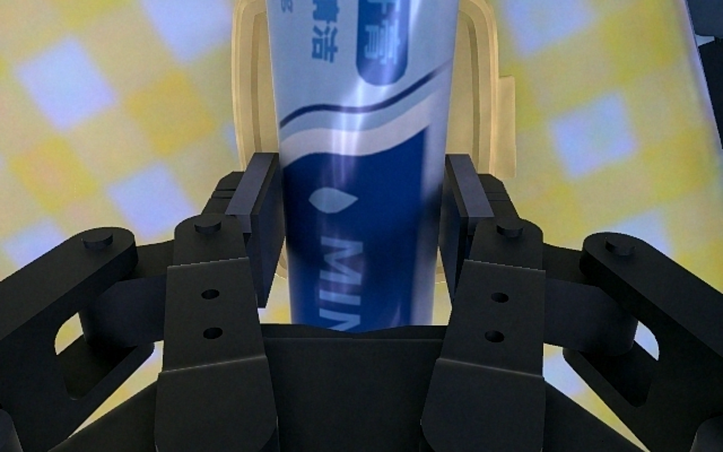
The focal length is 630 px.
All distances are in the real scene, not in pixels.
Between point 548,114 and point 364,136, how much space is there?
126 millimetres

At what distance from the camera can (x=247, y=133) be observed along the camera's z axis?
168mm

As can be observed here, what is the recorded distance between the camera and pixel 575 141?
0.239 metres

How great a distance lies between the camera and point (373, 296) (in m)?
0.142

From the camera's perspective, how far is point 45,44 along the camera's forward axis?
0.730 ft

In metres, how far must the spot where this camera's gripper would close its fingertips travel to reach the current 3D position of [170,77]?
0.111

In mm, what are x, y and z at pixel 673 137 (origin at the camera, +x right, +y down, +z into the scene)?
(118, -33, 238)

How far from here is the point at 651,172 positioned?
0.244 metres

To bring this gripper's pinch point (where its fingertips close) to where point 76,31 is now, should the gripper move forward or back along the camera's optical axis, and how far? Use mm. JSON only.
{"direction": "forward", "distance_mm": 65}

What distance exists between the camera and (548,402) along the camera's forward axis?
77 millimetres

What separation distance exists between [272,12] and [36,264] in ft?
0.226

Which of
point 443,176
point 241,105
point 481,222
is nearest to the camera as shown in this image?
point 481,222

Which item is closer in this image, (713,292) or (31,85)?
(713,292)

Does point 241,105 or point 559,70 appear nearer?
point 241,105

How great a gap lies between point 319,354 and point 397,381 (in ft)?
0.038

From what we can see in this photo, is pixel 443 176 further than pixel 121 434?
Yes

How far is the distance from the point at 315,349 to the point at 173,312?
20 mm

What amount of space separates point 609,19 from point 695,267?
4.48 inches

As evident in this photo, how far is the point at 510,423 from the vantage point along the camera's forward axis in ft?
0.207

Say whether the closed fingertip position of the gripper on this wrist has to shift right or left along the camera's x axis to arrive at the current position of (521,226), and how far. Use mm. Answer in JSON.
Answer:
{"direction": "right", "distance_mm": 29}

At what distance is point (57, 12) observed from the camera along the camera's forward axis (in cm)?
21.8

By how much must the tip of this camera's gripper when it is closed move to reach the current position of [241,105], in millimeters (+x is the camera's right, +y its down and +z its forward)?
(-31, -25, 9)

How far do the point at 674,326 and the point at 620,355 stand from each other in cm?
2.5

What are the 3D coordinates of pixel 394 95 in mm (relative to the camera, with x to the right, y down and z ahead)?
(7, -26, 127)

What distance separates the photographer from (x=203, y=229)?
11.3 centimetres

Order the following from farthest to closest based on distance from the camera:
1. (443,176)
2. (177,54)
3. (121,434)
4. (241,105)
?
(177,54)
(241,105)
(443,176)
(121,434)

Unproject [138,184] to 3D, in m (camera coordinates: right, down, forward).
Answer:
(-0.088, -0.016, 0.248)
